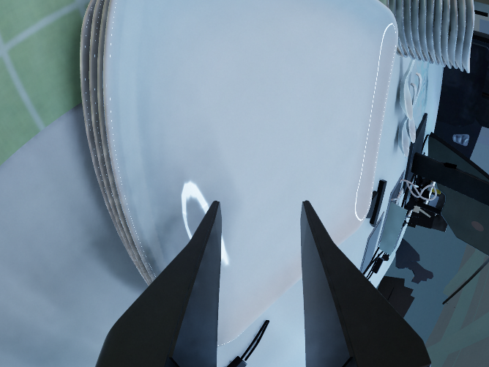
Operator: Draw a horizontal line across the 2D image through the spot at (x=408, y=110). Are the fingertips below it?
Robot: yes
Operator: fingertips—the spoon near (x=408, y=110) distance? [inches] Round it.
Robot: 17
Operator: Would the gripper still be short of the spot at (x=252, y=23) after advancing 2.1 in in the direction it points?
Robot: no
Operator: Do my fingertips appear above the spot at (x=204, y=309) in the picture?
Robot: yes
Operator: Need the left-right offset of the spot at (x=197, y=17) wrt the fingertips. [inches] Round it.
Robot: left 1
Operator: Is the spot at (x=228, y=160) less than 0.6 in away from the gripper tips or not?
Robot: no
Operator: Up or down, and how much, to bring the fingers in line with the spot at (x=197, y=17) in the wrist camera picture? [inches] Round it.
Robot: up 3
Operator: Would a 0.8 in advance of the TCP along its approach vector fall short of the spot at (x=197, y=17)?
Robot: no
